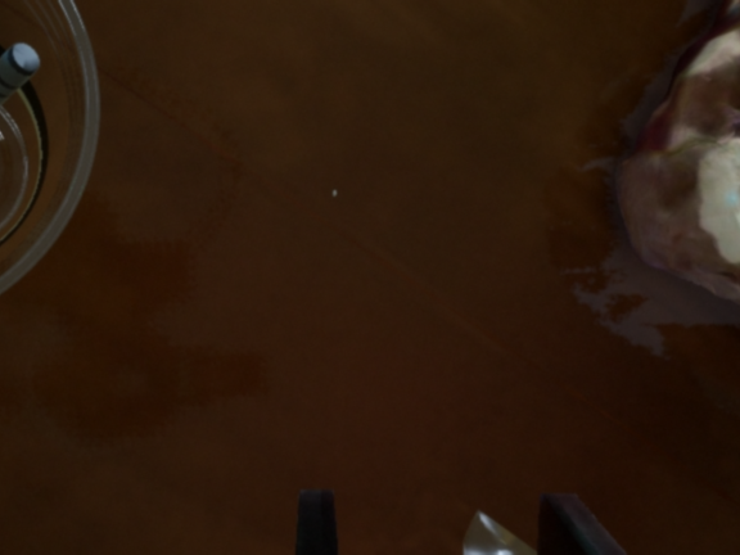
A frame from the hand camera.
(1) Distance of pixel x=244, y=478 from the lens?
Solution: ~28.4 centimeters
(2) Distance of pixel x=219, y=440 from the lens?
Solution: ~28.0 centimeters
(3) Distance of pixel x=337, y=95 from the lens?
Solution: ~29.5 centimeters
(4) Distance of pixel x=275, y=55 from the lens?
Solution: ~28.6 centimeters
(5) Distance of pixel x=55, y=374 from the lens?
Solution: ~26.0 centimeters
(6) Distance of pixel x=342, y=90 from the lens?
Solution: ~29.6 centimeters
